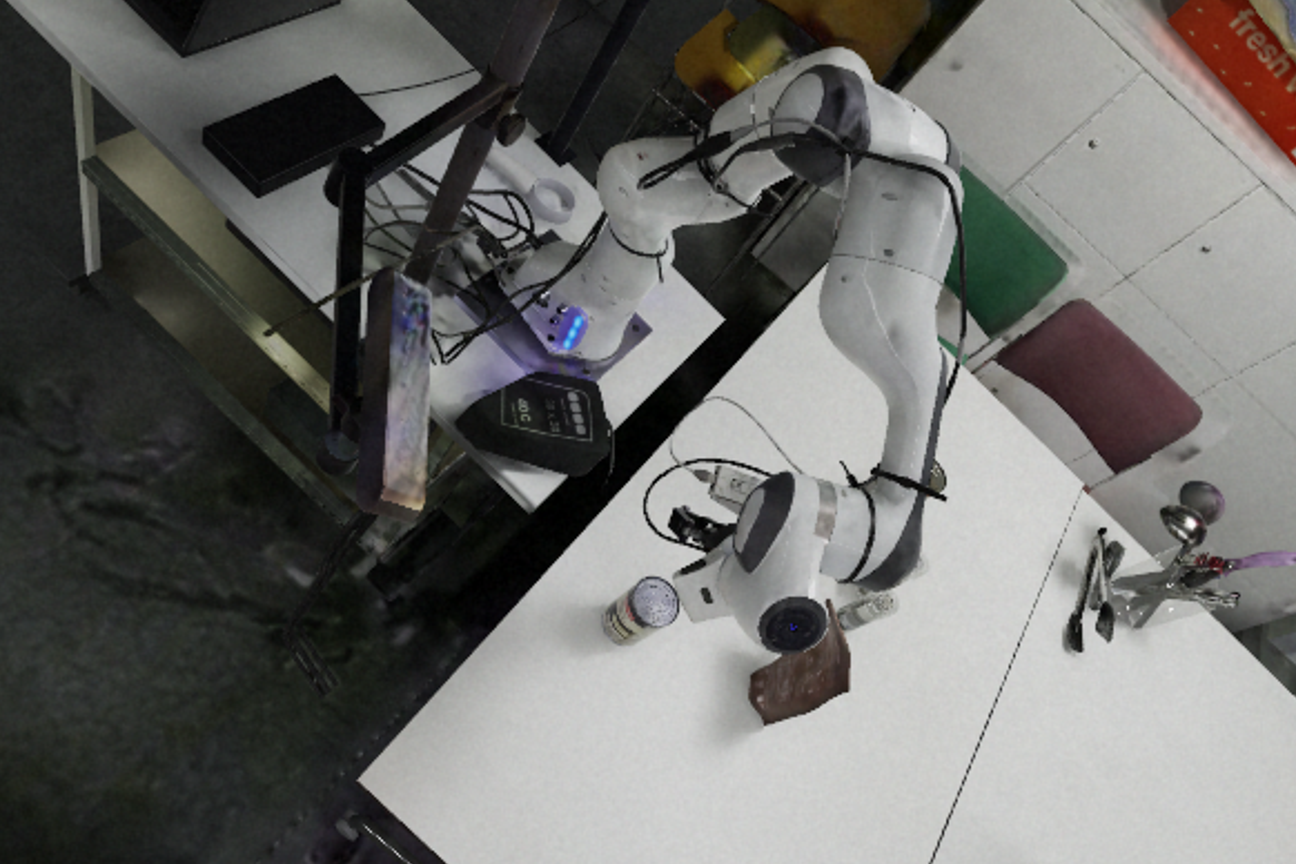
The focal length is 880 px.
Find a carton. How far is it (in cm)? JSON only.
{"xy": [1259, 21], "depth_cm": 201.2}
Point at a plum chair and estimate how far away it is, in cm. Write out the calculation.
Location: (1087, 359)
Endpoints: (1029, 330), (1151, 457)
Size in pixels = √((1151 − 1029)² + (457 − 330)²) = 176 px
Real size ≈ 47.5 cm
Distance from the camera = focal length × real size ÷ size in pixels = 880 × 47.5 ÷ 176 = 237.5 cm
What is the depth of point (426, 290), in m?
0.604
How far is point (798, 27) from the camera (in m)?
2.520
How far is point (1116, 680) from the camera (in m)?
1.731
